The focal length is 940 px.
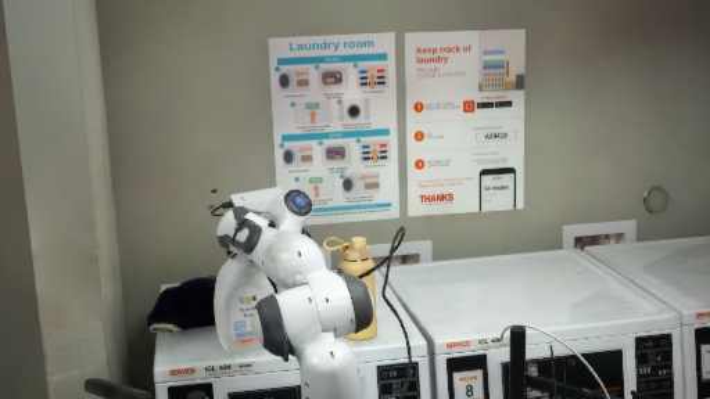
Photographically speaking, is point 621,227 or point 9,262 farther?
point 621,227

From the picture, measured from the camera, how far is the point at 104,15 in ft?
9.25

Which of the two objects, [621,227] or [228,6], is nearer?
[228,6]

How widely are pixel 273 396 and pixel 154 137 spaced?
39.38 inches

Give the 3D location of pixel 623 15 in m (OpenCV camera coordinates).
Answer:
(0.886, -0.607, 3.113)

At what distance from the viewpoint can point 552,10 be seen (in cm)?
306.5

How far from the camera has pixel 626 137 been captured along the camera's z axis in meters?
3.21

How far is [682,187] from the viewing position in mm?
3293

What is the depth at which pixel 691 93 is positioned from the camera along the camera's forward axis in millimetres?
3219

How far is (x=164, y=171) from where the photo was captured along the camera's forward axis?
2.96 m

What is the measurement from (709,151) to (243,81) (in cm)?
163.0

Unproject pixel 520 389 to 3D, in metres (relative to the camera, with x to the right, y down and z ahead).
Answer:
(0.271, 0.312, 1.544)

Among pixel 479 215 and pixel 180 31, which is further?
pixel 479 215

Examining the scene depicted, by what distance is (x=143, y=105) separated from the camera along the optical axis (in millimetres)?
2899

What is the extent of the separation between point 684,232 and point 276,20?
1.61 metres

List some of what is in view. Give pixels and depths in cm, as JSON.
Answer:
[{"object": "dark blue knitted cloth", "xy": [178, 302], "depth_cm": 254.1}]

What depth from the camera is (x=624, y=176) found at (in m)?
3.24

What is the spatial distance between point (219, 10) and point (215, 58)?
5.81 inches
